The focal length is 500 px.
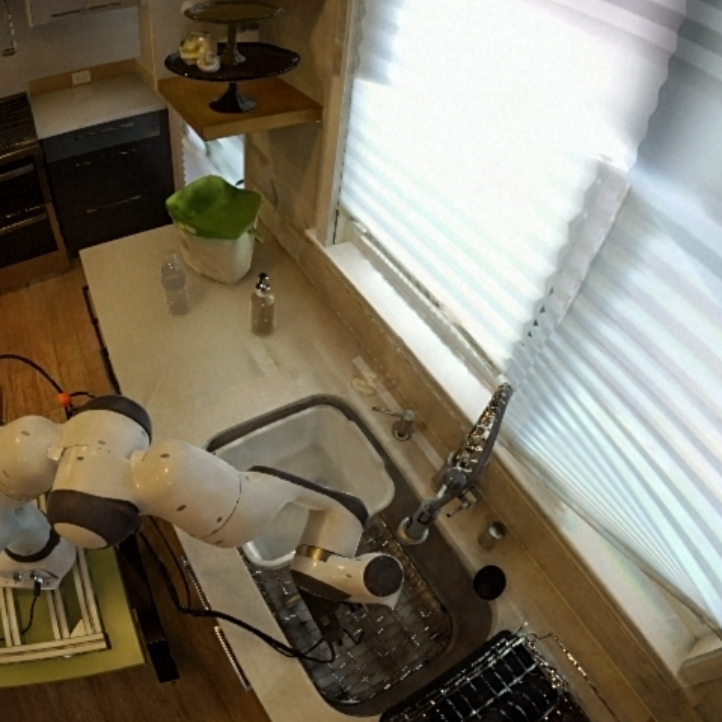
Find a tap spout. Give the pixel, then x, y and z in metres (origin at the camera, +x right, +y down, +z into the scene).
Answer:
[419,526], at (0.099, 0.269, 0.775)

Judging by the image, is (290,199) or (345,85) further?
(290,199)

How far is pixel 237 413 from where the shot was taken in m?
1.132

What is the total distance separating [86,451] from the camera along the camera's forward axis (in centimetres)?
53.4

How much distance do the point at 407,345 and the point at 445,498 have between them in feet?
1.548

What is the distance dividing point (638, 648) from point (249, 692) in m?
1.267

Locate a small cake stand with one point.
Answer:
(256, 14)

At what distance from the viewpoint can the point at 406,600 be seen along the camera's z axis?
3.765 feet

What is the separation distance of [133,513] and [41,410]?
188.0 cm

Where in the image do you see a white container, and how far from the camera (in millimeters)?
(220, 205), 1265 millimeters

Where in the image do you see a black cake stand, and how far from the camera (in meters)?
(269, 67), 0.928 meters

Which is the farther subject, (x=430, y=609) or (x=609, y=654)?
(x=430, y=609)

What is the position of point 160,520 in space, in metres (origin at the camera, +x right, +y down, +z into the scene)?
(-0.766, 0.656, 1.795)

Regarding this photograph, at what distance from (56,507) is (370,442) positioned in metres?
0.787

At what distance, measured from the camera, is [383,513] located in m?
1.251

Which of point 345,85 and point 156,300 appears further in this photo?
point 156,300

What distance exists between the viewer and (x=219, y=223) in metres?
1.225

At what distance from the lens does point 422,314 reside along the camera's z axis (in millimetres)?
1196

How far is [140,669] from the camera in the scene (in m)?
1.415

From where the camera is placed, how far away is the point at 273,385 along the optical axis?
1.201 meters

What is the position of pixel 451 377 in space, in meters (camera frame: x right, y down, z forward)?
(0.198, 0.038, 1.079)
